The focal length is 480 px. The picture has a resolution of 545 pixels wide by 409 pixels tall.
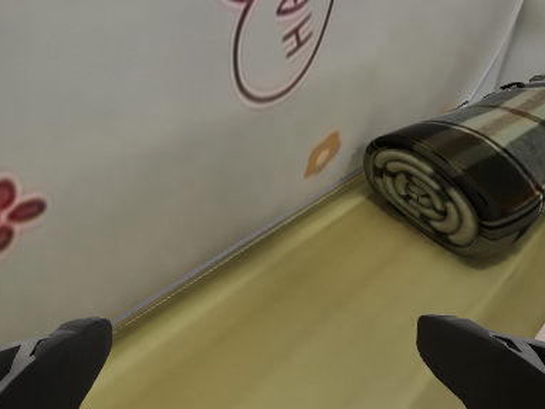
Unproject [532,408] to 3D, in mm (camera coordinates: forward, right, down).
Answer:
(86, 45, 35)

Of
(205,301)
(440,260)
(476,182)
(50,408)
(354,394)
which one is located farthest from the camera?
(440,260)

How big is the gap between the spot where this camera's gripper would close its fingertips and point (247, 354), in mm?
184

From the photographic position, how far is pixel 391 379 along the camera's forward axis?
29.4 cm

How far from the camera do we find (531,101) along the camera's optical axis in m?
0.465

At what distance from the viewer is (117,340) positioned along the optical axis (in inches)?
11.82

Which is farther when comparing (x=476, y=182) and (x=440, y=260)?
(x=440, y=260)

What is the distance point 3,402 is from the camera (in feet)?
0.244

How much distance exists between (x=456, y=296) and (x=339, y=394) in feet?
0.419

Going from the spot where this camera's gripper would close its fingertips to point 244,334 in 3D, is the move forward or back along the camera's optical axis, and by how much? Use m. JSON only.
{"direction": "forward", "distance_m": 0.187}

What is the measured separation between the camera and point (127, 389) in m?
0.273

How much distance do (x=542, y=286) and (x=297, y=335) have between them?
198mm

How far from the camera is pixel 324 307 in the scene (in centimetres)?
33.7

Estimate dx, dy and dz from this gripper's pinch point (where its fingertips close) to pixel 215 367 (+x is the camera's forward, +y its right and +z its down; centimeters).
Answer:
(16.5, -3.3, 6.2)

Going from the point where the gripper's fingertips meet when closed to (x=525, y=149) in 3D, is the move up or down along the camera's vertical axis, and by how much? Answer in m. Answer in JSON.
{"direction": "up", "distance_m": 0.081}

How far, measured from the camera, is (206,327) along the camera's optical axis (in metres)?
0.315

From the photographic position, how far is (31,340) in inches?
4.00

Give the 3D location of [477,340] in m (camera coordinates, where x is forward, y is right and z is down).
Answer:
(0.105, 0.044, 0.029)

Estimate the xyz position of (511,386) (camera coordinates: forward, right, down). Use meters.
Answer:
(0.092, 0.045, 0.034)

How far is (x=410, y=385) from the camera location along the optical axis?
0.292 m

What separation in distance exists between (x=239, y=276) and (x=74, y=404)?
254 mm

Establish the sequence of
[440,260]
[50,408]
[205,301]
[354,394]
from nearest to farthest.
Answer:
[50,408]
[354,394]
[205,301]
[440,260]

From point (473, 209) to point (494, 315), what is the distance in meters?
0.078

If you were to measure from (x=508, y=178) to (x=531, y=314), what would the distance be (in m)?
0.101

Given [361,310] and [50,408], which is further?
[361,310]

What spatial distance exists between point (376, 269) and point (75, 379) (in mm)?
298

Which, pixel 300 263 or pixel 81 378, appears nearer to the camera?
pixel 81 378
